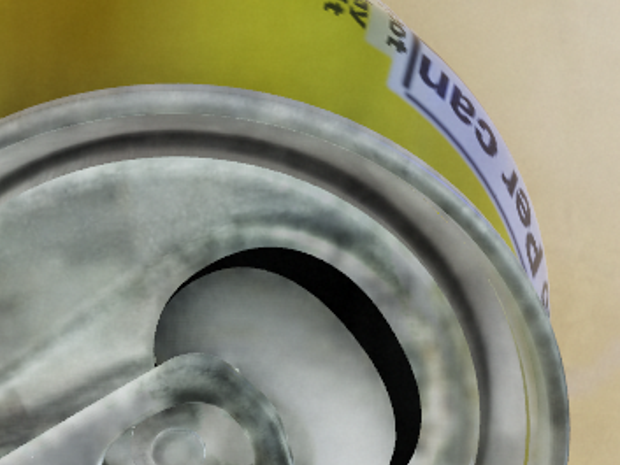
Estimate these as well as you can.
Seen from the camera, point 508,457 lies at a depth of eight centimetres.
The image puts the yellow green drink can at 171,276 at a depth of seven centimetres.
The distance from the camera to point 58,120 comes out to six centimetres.
